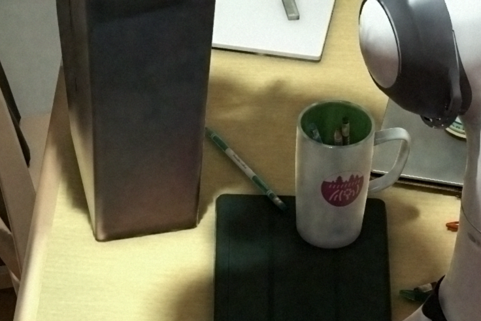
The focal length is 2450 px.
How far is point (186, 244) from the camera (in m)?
2.737
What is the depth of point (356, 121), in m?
2.683
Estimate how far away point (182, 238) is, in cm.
274.4
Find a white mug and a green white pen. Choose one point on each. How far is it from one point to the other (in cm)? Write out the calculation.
White mug: at (337, 198), depth ~ 266.3 cm
Green white pen: at (236, 161), depth ~ 283.1 cm
Gap across the image ~ 11.9 cm
Depth gap = 283.1 - 266.3 = 16.8 cm
Distance = sqrt(gap across the image**2 + depth gap**2) = sqrt(11.9**2 + 16.8**2) = 20.6 cm
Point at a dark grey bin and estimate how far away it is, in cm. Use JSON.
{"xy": [112, 63], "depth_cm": 256.1}
